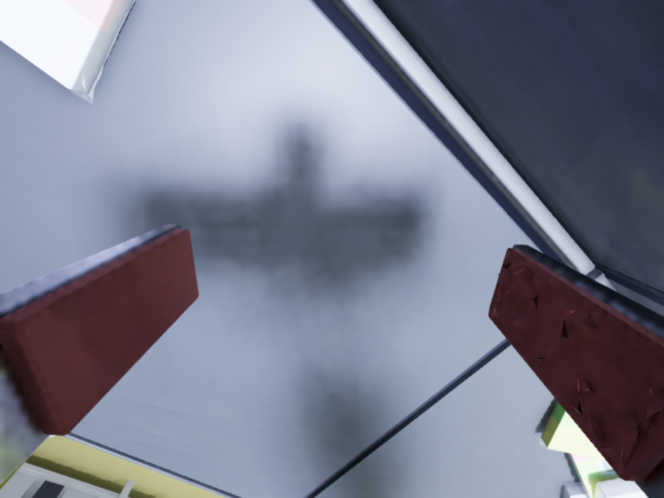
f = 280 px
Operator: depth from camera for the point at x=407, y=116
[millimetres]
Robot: I'd estimate 140mm.
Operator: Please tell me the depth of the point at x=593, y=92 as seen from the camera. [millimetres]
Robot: I'd estimate 81mm.
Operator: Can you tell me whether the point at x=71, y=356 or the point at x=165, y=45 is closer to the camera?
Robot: Closer: the point at x=71, y=356
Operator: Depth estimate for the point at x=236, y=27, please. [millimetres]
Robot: Estimated at 122mm.
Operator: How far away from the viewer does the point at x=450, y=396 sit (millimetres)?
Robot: Its depth is about 219mm.
